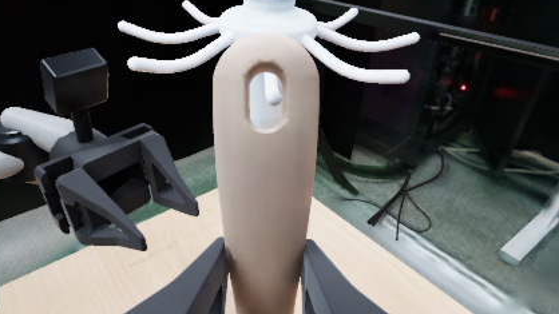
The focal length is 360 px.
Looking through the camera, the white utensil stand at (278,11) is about 12.9 centimetres away.
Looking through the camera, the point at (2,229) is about 138.7 centimetres away.
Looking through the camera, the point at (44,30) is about 103.1 centimetres away.
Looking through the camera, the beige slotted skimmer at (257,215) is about 9.2 centimetres away.
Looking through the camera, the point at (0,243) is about 132.5 centimetres away.
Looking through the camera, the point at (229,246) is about 10.2 centimetres away.
